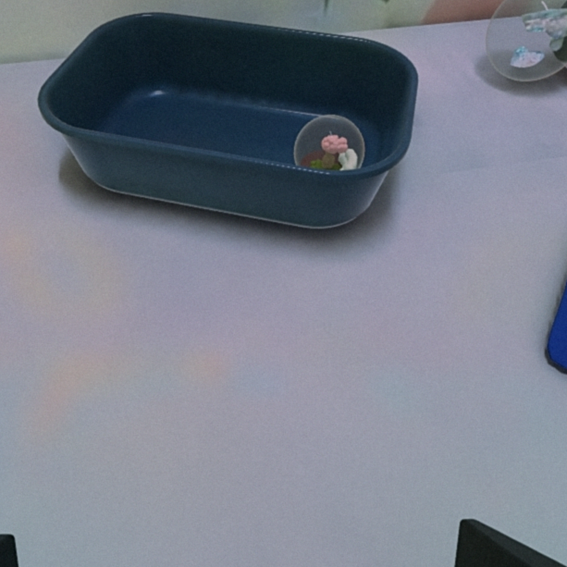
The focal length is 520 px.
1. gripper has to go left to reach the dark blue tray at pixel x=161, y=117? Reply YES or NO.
YES.
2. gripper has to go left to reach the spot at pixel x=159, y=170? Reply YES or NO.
YES.
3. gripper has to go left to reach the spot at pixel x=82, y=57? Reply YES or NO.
YES.
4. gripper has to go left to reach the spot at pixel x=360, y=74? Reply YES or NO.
NO.
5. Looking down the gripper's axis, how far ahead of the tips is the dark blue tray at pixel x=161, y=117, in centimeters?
36.3 cm.
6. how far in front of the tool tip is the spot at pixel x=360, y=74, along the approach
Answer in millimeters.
344 mm.
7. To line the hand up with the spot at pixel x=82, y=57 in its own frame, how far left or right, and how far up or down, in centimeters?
11.9 cm left, then 15.2 cm up.
